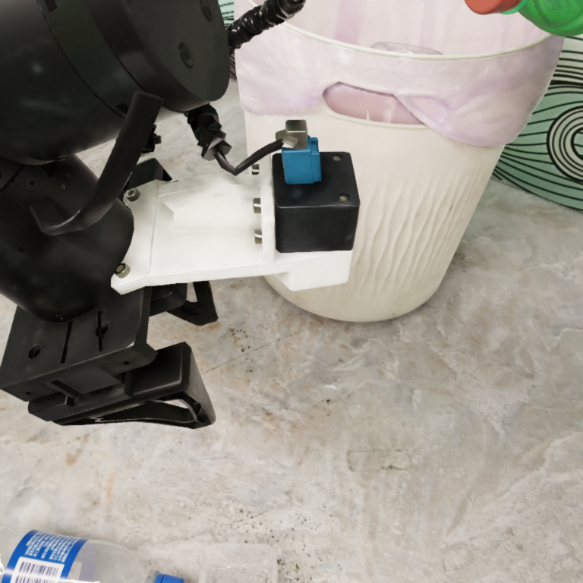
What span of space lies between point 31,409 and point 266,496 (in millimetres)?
285

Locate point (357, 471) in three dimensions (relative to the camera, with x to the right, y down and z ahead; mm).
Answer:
(57, 153, 493)

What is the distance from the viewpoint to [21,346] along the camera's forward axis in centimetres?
22.5

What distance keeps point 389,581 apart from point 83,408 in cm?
31.1

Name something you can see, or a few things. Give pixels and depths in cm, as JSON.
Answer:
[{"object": "container", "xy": [483, 86], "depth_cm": 39.5}]

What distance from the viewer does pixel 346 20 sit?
59.7 cm

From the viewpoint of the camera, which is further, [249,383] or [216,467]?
[249,383]

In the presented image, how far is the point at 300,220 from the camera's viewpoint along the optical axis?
0.677 feet

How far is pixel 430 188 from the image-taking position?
18.28 inches

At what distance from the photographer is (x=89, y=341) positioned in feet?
0.688

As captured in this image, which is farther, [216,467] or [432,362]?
[432,362]

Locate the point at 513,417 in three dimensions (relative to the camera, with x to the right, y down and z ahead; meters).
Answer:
(0.206, 0.117, 0.538)

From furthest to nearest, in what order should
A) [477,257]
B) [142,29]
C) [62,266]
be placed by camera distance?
[477,257], [62,266], [142,29]

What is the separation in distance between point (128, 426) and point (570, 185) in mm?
636

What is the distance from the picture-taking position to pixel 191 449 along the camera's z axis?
1.635ft

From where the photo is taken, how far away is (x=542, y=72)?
41.4 cm

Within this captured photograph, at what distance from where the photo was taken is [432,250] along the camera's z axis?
1.759ft
